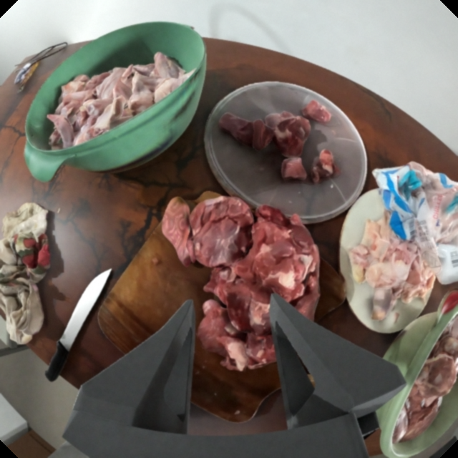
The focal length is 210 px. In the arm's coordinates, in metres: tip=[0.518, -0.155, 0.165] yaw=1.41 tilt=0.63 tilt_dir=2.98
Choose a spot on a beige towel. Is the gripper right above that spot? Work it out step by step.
Beige towel: at (25, 264)
Going straight down, the gripper lands at: (229, 290)
Error right in the picture ≈ -0.348 m
Error up in the picture ≈ 0.022 m
Picture right, in the arm's axes = (cos(yaw), sin(yaw)) = (cos(1.41), sin(1.41)) = (0.160, 0.987)
Picture up, in the arm's axes = (-sin(yaw), cos(yaw)) = (-0.987, 0.160)
Move = error right × picture right + error up × picture up = -0.348 × (0.160, 0.987) + 0.022 × (-0.987, 0.160) = (-0.077, -0.340) m
Goal = tip + move = (0.518, -0.155) + (-0.077, -0.340) = (0.441, -0.495) m
Length of the move = √((-0.077)² + (-0.340)²) = 0.349 m
Lined up (within 0.02 m)? 0.349 ≥ 0.02, so no
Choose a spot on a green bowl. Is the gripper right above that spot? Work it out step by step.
Green bowl: at (164, 124)
Going straight down, the gripper lands at: (229, 290)
Error right in the picture ≈ -0.066 m
Error up in the picture ≈ 0.178 m
Picture right, in the arm's axes = (cos(yaw), sin(yaw)) = (cos(1.41), sin(1.41)) = (0.160, 0.987)
Picture up, in the arm's axes = (-sin(yaw), cos(yaw)) = (-0.987, 0.160)
Move = error right × picture right + error up × picture up = -0.066 × (0.160, 0.987) + 0.178 × (-0.987, 0.160) = (-0.186, -0.037) m
Goal = tip + move = (0.518, -0.155) + (-0.186, -0.037) = (0.332, -0.192) m
Length of the move = √((-0.186)² + (-0.037)²) = 0.190 m
Lined up (within 0.02 m)? 0.190 ≥ 0.02, so no
